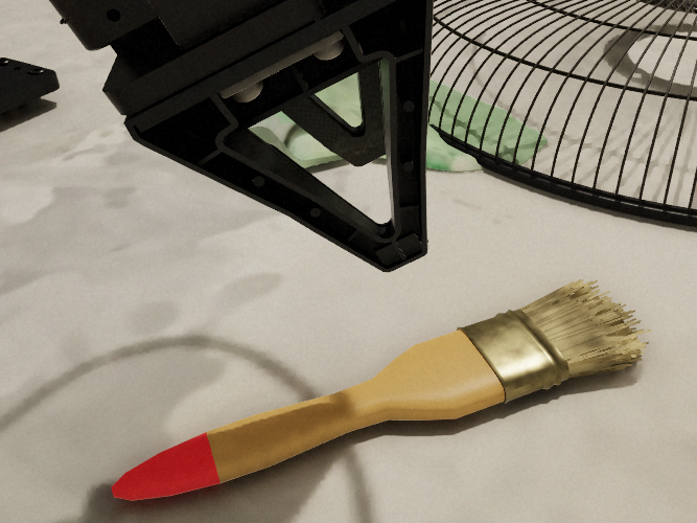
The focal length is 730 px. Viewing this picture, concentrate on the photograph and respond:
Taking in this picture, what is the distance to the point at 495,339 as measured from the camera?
284 millimetres

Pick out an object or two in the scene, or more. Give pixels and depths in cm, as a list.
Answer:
- yellow paint brush (535,362): 27.3 cm

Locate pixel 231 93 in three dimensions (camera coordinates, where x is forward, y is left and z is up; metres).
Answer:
(0.147, 0.023, 0.033)

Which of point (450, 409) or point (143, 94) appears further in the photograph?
point (450, 409)

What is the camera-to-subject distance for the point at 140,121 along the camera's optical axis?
147 millimetres

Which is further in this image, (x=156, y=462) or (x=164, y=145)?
(x=156, y=462)

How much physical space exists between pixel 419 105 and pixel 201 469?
14.8cm

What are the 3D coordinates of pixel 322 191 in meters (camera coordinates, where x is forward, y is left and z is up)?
(0.182, 0.006, 0.017)

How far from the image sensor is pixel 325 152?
1.400ft

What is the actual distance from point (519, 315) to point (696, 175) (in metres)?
0.132

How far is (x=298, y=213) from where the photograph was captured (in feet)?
0.595

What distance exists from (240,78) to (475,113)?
0.335 metres

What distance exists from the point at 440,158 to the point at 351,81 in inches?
4.19

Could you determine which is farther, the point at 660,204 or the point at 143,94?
the point at 660,204

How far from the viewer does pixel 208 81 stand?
0.144 meters

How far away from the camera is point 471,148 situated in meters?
0.421

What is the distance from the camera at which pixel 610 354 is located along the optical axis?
0.902 feet

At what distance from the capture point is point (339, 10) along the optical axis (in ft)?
0.454
